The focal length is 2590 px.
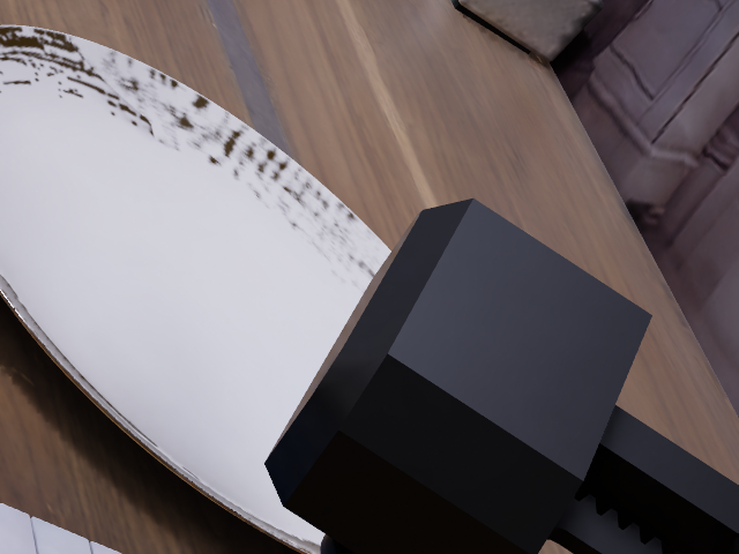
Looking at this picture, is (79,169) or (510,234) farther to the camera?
(79,169)

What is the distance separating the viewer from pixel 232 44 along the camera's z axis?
1.092 metres

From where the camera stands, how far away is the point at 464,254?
0.390 metres

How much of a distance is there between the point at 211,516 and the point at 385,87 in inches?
16.98

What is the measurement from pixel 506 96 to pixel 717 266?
0.145 m

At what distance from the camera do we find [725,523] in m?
0.385

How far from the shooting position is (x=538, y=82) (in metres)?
1.354

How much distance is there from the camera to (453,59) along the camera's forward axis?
1.284 m

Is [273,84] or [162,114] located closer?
[162,114]

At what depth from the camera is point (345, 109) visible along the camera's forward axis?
1128mm

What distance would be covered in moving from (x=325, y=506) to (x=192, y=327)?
49.8cm

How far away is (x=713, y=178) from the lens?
1.261m

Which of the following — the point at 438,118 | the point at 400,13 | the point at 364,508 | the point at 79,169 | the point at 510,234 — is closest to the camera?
the point at 364,508

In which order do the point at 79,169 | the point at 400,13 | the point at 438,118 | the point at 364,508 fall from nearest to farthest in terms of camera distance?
1. the point at 364,508
2. the point at 79,169
3. the point at 438,118
4. the point at 400,13

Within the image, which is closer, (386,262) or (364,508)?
(364,508)

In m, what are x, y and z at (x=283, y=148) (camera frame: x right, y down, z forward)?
(-0.035, -0.052, 1.045)

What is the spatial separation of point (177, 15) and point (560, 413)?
0.718m

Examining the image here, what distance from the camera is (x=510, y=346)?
38.0 cm

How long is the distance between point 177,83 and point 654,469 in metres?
0.613

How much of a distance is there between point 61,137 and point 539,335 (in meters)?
0.541

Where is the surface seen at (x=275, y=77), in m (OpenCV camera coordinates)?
(-0.040, -0.085, 1.098)

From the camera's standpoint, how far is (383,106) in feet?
3.818

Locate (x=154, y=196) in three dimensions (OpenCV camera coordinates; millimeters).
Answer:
(-77, -29, 923)
